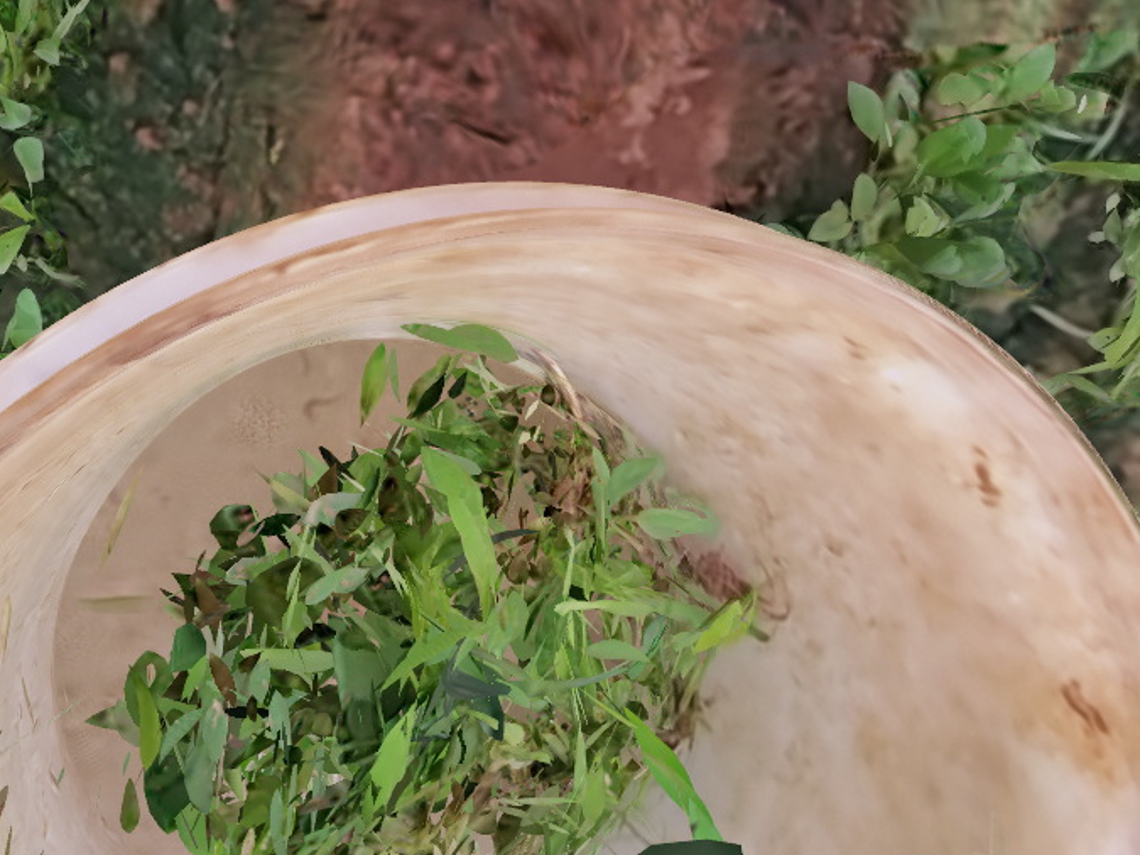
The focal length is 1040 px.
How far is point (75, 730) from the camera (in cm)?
36.8
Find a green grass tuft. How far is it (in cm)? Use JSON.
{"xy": [676, 776], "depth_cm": 33.4}
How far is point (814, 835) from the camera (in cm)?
31.6
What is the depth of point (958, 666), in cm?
26.2
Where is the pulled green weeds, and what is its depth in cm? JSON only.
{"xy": [266, 656], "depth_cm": 34.4}
